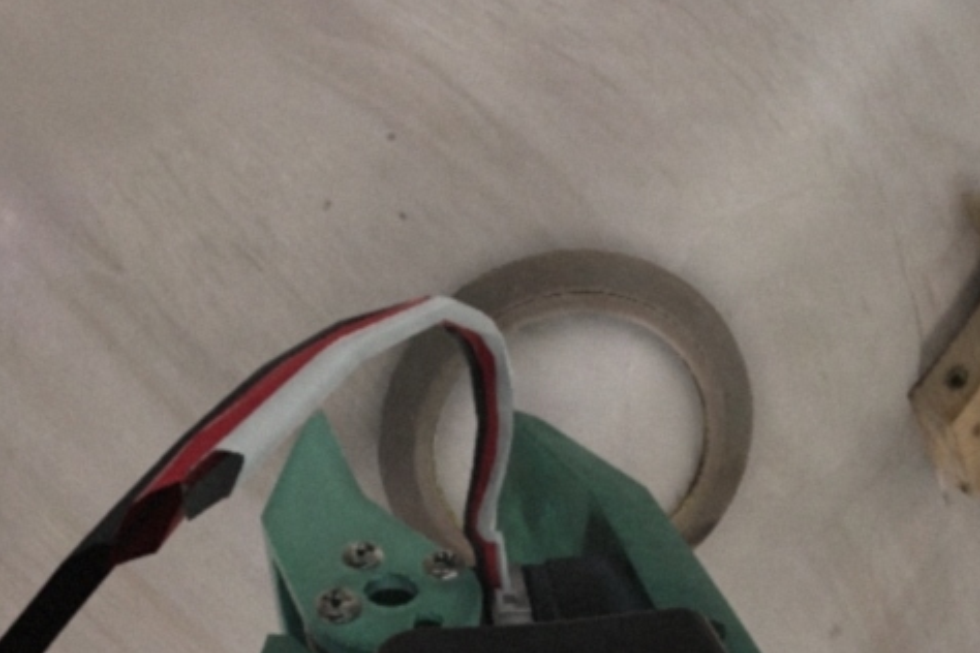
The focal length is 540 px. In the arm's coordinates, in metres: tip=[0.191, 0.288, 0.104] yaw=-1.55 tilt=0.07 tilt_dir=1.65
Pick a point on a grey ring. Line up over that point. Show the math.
Grey ring: pixel (730, 441)
Going straight down, the gripper lands at: (430, 464)
Gap right in the picture ≈ 0.082 m
Gap up in the picture ≈ 0.005 m
Picture right, in the arm's axes = (cos(yaw), sin(yaw)) = (cos(-1.55), sin(-1.55)) = (0.021, -1.000)
Picture up, in the arm's axes = (-sin(yaw), cos(yaw)) = (1.000, 0.021)
Move = gap right × picture right + gap up × picture up = 0.082 × (0.021, -1.000) + 0.005 × (1.000, 0.021) = (0.007, -0.082) m
Target = tip + move = (0.191, 0.288) + (0.007, -0.082) = (0.198, 0.206) m
Distance to move = √(0.007² + (-0.082)²) = 0.082 m
Already lined up (within 0.02 m)? 0.082 ≥ 0.02, so no
